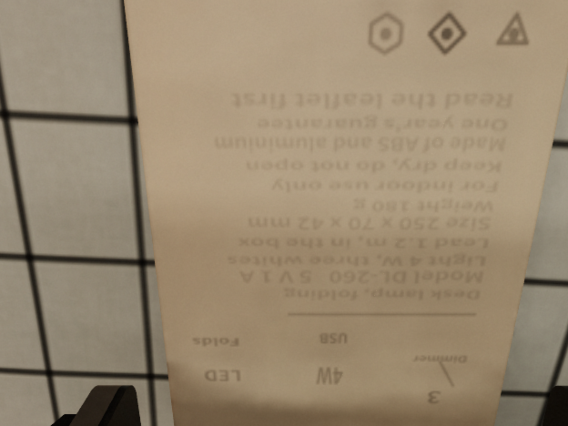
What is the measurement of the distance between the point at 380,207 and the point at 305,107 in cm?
2.4

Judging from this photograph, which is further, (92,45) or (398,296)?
(92,45)

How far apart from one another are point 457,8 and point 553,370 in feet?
0.481

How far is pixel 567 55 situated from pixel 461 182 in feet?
0.090

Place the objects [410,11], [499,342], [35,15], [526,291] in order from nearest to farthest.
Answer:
[410,11] → [499,342] → [35,15] → [526,291]

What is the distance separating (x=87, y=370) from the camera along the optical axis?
0.164 meters

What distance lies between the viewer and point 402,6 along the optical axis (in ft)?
0.241

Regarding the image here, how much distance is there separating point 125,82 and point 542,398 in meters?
0.186

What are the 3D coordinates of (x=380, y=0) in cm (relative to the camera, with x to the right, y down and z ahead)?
(1.6, -3.6, 7.3)

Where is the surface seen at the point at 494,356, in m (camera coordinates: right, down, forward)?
(0.047, 0.032, 0.095)

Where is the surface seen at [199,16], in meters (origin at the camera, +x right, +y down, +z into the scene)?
(-0.014, -0.033, 0.075)

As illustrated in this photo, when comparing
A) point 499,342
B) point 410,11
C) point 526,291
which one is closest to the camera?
point 410,11

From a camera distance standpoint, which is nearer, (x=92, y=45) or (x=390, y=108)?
(x=390, y=108)

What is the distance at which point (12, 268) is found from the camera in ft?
0.494

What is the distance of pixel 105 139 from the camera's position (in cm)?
13.6

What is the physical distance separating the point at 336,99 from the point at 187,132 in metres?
0.028

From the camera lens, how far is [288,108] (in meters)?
0.079

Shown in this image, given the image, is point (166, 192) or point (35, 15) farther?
point (35, 15)

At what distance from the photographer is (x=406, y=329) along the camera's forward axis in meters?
0.093

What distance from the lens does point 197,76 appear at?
3.06 inches

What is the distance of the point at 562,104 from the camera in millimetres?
130

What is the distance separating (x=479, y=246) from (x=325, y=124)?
0.131 feet

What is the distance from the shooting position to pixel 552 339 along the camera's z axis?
0.156 m
